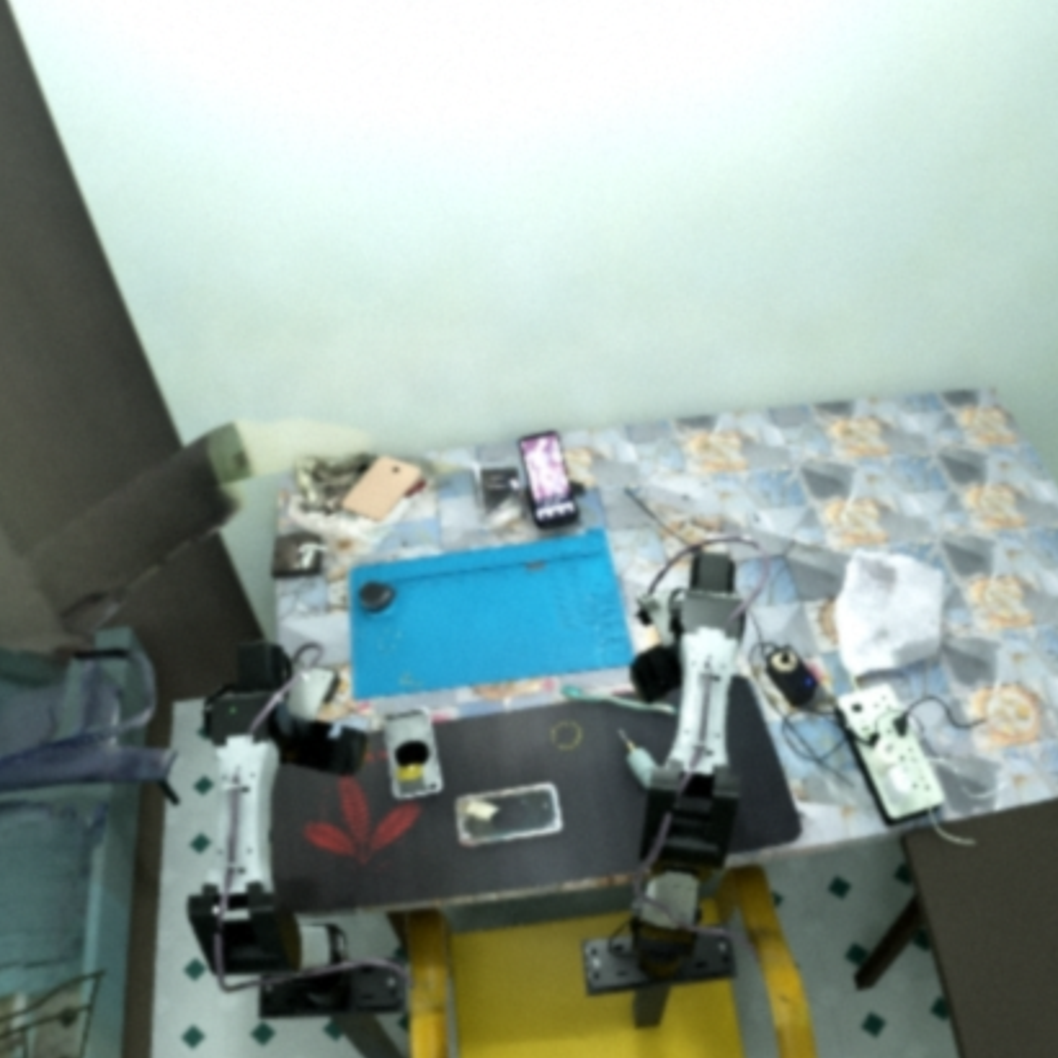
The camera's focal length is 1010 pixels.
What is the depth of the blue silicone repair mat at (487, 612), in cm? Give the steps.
True size ≈ 46.6 cm
Edge pixels: (351, 630), (618, 595)
Apparent size = √((618 − 351)² + (630 − 595)²) = 269 px
Depth = focal length × true size ÷ apparent size = 1010 × 46.6 ÷ 269 = 175.0 cm
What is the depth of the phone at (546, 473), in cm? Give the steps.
True size ≈ 16.0 cm
Edge pixels: (537, 433), (557, 521)
Apparent size = √((557 − 537)² + (521 − 433)²) = 90 px
Depth = focal length × true size ÷ apparent size = 1010 × 16.0 ÷ 90 = 179.6 cm
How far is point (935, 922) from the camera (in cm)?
127.1
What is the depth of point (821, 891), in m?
2.049
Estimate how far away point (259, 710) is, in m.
1.090
